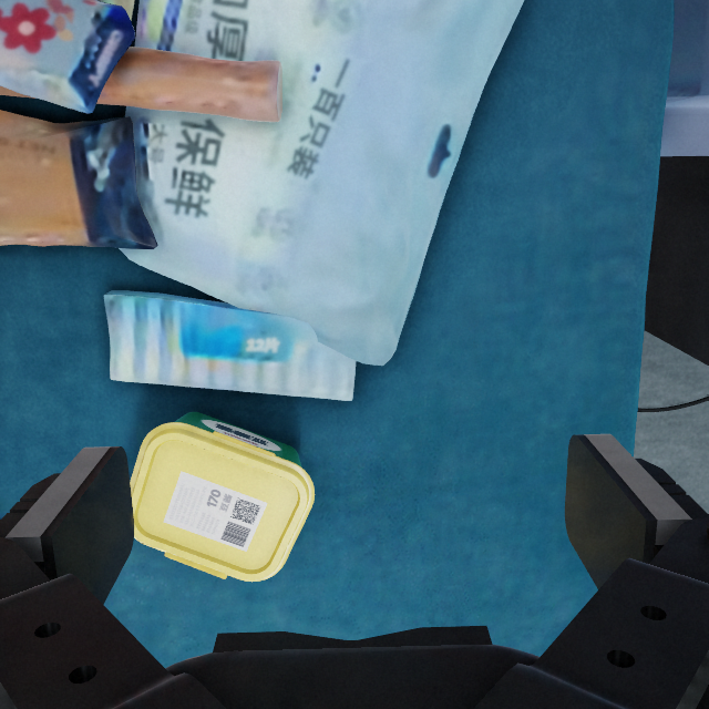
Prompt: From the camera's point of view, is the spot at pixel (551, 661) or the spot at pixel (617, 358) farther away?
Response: the spot at pixel (617, 358)

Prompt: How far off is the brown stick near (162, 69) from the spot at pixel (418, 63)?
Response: 5.1 inches

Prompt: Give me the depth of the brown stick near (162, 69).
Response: 14.4 inches

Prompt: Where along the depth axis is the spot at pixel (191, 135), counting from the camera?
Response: 15.6 inches

